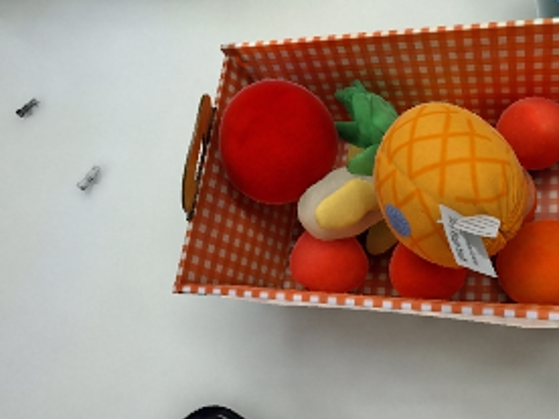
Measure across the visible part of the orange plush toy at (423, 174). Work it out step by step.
Real span ~ 8.4 cm
Opposite edges: (405, 246), (443, 103)
Span in pixels = sqrt((443 - 405)**2 + (246 - 103)**2) = 148 px
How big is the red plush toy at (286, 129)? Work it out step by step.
Real span ~ 7.7 cm
Opposite edges: (232, 184), (317, 99)
Span in pixels = sqrt((317 - 232)**2 + (184 - 99)**2) = 120 px
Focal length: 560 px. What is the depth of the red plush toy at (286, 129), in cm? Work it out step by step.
Depth = focal length * real span / span in pixels = 560 * 7.7 / 120 = 35.9 cm
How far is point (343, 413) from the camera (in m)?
0.387
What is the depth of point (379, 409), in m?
0.381
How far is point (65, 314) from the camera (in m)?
0.491
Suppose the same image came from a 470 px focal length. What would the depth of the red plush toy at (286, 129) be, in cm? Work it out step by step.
Depth = focal length * real span / span in pixels = 470 * 7.7 / 120 = 30.2 cm
